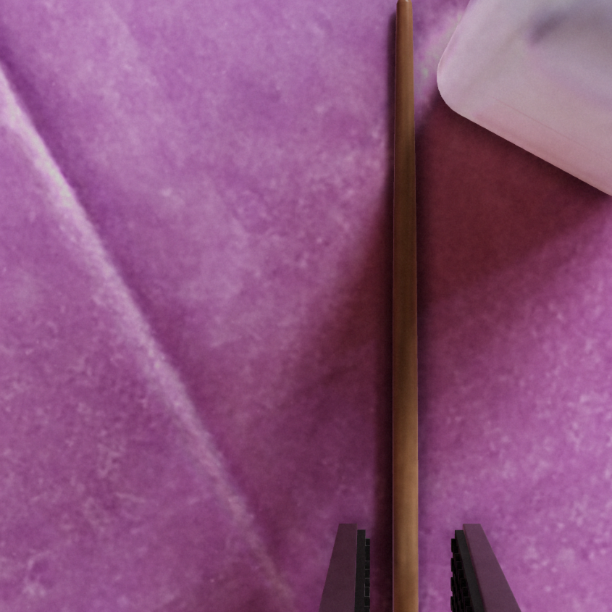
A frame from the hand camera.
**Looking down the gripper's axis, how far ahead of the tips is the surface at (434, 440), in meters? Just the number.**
0.022

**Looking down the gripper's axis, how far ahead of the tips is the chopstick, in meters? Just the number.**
0.018

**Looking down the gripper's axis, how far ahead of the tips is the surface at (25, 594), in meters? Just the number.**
0.021

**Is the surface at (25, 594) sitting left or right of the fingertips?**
left

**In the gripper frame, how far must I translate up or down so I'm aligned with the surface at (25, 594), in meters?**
down: 0.017

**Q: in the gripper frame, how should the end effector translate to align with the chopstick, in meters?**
left: 0.001, up: 0.088

